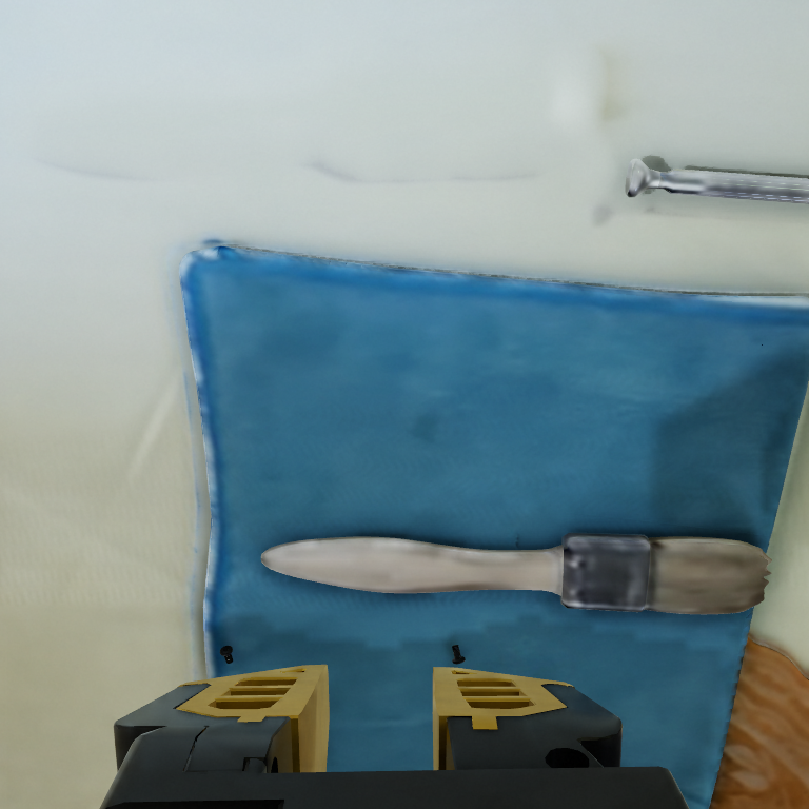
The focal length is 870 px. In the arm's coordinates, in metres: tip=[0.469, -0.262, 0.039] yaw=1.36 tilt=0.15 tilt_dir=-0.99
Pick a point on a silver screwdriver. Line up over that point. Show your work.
Silver screwdriver: pixel (635, 171)
Where the gripper would land: (421, 511)
Offset right in the image ≈ 0.061 m
Offset up in the image ≈ 0.109 m
Image right, in the arm's axes = (cos(yaw), sin(yaw)) = (cos(1.36), sin(1.36)) = (0.209, 0.978)
Image up, in the arm's axes = (-sin(yaw), cos(yaw)) = (-0.978, 0.209)
Move = offset right × image right + offset up × image up = 0.061 × (0.209, 0.978) + 0.109 × (-0.978, 0.209) = (-0.094, 0.082) m
Target = tip + move = (0.469, -0.262) + (-0.094, 0.082) = (0.375, -0.180) m
Length of the move = √((-0.094)² + 0.082²) = 0.125 m
Lined up to begin with (within 0.02 m)? 0.125 ≥ 0.02, so no
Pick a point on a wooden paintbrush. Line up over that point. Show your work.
Wooden paintbrush: pixel (676, 560)
Where the gripper would land: (421, 511)
Offset right in the image ≈ 0.081 m
Offset up in the image ≈ -0.009 m
Image right, in the arm's axes = (cos(yaw), sin(yaw)) = (cos(1.36), sin(1.36)) = (0.209, 0.978)
Image up, in the arm's axes = (-sin(yaw), cos(yaw)) = (-0.978, 0.209)
Move = offset right × image right + offset up × image up = 0.081 × (0.209, 0.978) + (-0.009) × (-0.978, 0.209) = (0.026, 0.077) m
Target = tip + move = (0.469, -0.262) + (0.026, 0.077) = (0.495, -0.185) m
Length of the move = √(0.026² + 0.077²) = 0.081 m
Lined up to begin with (within 0.02 m)? 0.081 ≥ 0.02, so no
